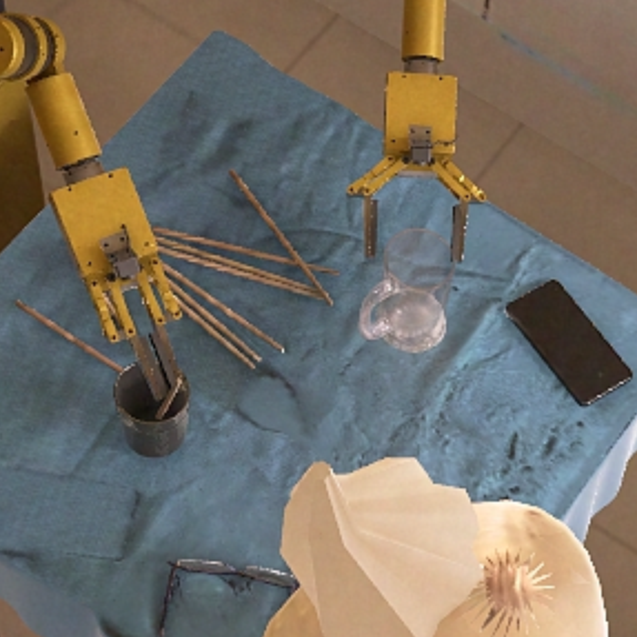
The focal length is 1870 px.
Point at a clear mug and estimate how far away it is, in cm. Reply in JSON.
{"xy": [420, 320], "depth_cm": 219.6}
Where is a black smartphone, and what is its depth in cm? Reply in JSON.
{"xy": [553, 314], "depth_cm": 229.8}
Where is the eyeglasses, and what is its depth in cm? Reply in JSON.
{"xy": [209, 569], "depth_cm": 206.9}
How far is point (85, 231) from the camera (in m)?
1.933
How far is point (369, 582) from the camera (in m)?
1.218
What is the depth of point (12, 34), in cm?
184.8
